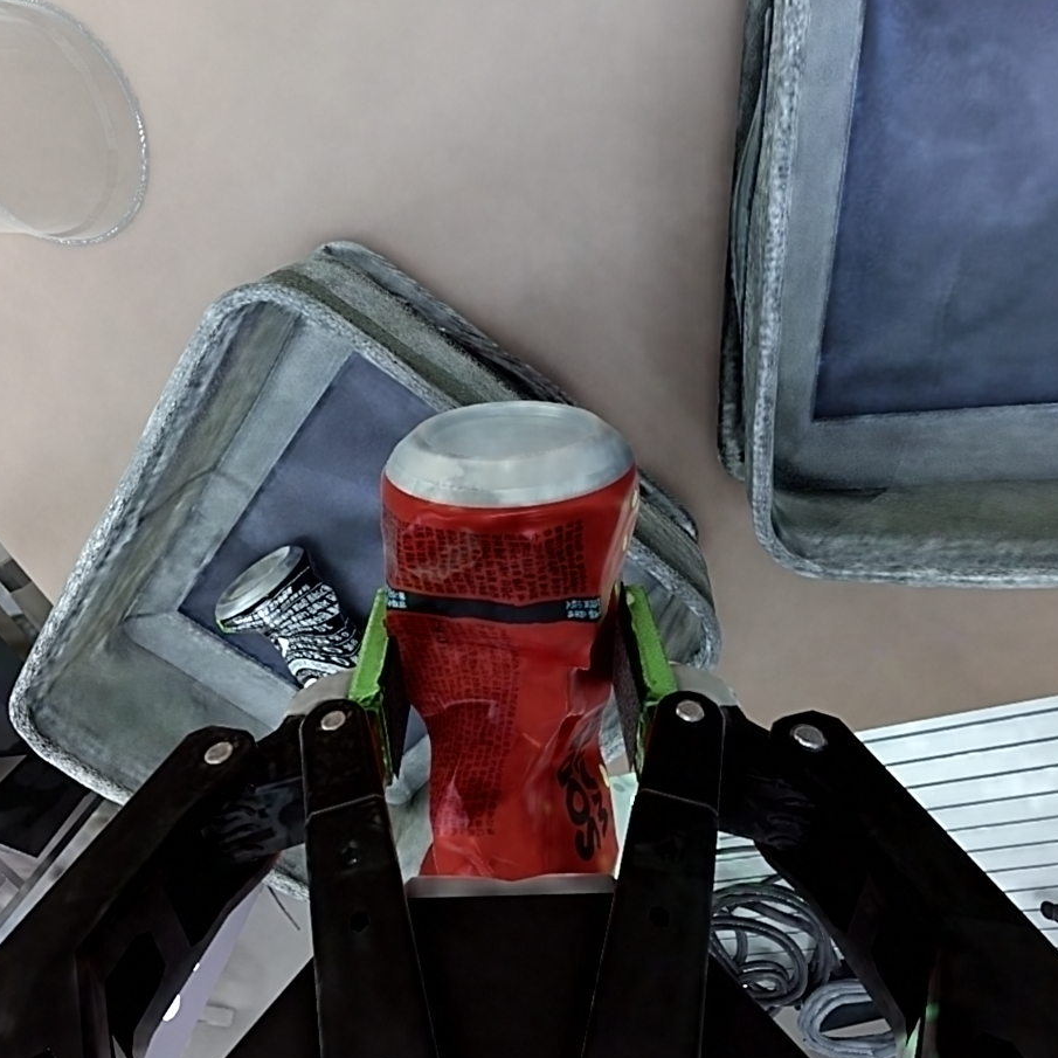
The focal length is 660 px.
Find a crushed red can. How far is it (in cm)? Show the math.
Location: (526, 713)
Edges: (397, 638), (613, 643)
Size in the image = sqrt((613 - 397)**2 + (643 - 638)**2) = 216 px
True size ~ 4.9 cm
Distance = focal length * true size / size in the image = 660 * 4.9 / 216 = 15.0 cm
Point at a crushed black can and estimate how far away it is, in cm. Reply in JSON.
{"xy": [315, 614], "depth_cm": 32.6}
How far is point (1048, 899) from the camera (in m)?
0.59
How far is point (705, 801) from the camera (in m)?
0.10
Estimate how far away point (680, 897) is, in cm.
8.2
